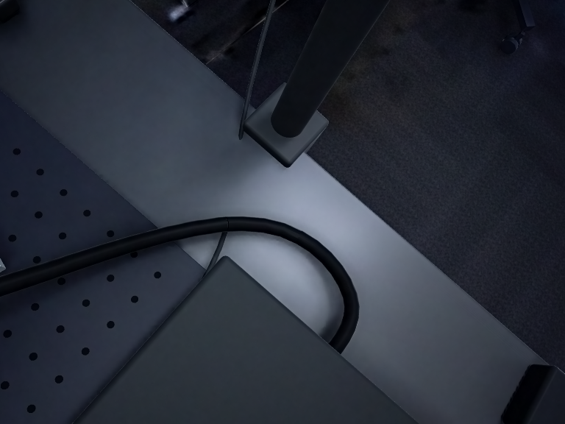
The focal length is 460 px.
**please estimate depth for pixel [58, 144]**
0.38 m

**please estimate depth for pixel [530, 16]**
1.44 m

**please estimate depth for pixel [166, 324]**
0.29 m

